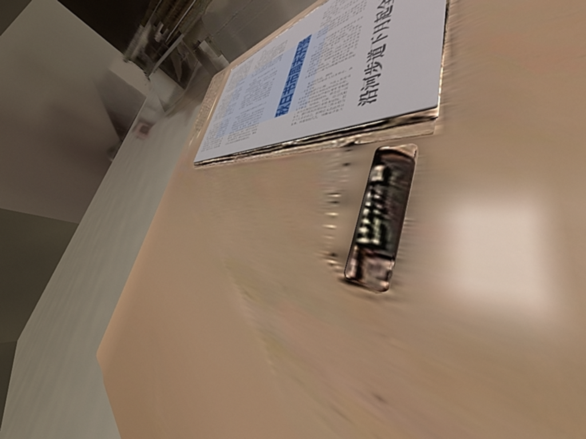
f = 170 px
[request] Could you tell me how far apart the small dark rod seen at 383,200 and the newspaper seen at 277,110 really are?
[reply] Roughly 15.2 cm.
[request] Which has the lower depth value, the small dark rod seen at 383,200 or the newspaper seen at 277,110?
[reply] The small dark rod.
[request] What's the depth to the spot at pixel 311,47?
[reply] Roughly 18.5 cm.
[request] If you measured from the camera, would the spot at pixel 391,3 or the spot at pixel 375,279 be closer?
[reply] The spot at pixel 375,279.
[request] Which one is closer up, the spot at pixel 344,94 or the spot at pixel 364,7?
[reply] The spot at pixel 344,94.
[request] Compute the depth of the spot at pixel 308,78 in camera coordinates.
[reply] Roughly 16.9 cm.
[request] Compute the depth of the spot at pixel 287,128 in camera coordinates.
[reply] Roughly 16.2 cm.
